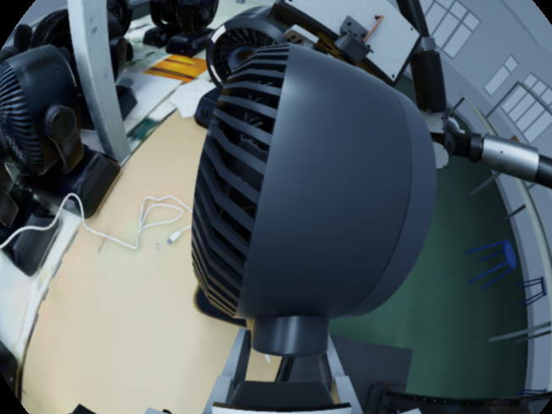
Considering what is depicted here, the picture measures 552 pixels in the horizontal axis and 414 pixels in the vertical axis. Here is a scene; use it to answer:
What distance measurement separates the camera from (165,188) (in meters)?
0.36

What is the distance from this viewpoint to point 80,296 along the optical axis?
0.753 ft

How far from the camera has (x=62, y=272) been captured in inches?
9.18

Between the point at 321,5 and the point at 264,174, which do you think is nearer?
the point at 264,174

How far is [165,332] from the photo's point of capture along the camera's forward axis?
25.2 cm

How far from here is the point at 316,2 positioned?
14.2 centimetres

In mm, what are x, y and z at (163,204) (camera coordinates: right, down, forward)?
(-187, -4, 341)

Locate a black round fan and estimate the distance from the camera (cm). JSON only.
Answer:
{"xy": [364, 188], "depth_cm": 7.0}

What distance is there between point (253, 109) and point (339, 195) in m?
0.04

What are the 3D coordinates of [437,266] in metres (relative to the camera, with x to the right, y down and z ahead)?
(1.311, 0.482, 1.446)

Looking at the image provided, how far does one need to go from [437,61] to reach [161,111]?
55.4 cm

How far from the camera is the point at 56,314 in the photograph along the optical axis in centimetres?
19.9

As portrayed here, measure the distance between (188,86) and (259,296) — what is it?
59.3 cm

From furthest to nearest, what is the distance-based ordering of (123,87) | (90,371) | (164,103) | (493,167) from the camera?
(164,103) → (123,87) → (493,167) → (90,371)

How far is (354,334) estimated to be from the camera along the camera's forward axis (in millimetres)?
1039

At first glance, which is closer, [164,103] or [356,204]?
[356,204]

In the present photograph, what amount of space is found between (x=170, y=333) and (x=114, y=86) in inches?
14.81

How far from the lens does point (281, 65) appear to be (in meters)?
0.07
